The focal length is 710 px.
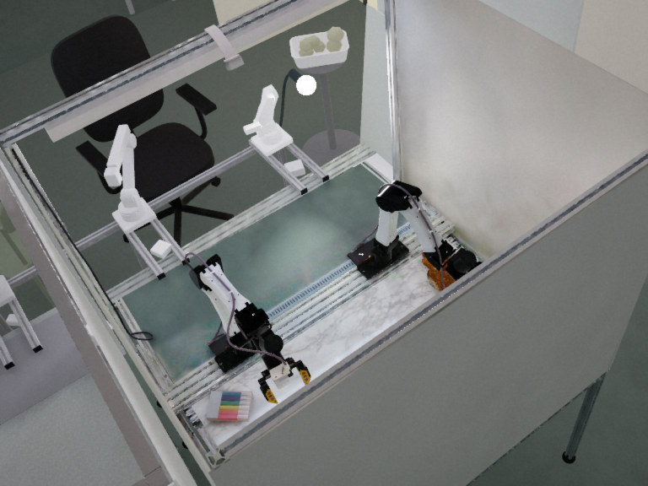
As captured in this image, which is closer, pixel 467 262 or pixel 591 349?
pixel 591 349

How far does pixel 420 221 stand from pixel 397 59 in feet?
1.881

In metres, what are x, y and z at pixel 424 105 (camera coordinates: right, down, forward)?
(0.346, -0.470, 2.449)

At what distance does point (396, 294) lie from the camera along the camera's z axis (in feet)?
8.342

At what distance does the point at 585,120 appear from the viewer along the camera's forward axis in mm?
1837

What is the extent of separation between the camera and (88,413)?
7.776 feet

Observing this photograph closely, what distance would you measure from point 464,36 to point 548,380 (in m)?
1.012

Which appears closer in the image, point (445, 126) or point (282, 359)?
point (282, 359)

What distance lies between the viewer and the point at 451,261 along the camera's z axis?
7.667ft

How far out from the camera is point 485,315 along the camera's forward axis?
4.763 ft

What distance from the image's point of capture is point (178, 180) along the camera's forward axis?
11.469 feet

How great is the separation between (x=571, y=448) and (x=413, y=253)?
1.006 meters

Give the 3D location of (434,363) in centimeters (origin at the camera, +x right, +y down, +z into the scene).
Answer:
(22.4, 24.3, 144.5)

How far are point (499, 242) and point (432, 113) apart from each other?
20.06 inches

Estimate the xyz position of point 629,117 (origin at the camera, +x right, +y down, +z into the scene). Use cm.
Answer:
(73.2, -30.0, 170.9)

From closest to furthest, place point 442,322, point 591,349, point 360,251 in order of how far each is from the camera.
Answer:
1. point 442,322
2. point 591,349
3. point 360,251

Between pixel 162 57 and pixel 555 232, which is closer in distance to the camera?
pixel 555 232

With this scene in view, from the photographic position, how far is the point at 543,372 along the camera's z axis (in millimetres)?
1931

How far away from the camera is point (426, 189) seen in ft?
9.033

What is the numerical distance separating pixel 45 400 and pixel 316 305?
978 mm

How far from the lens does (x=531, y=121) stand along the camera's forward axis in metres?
2.018

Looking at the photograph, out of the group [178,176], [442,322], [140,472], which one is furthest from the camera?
[178,176]

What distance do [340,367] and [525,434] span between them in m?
1.176
